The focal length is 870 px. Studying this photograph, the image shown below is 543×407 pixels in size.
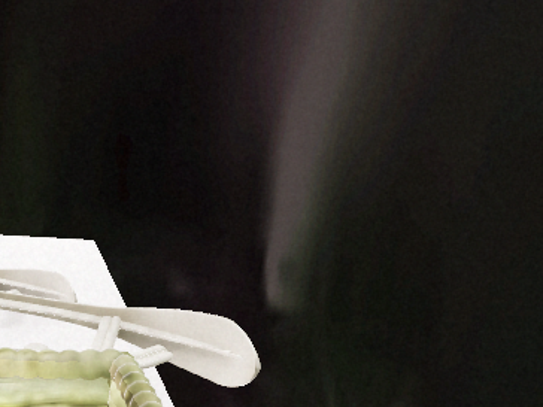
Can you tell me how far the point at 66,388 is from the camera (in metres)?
0.220

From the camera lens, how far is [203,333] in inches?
15.24

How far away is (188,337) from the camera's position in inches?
15.38

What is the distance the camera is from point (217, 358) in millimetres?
385
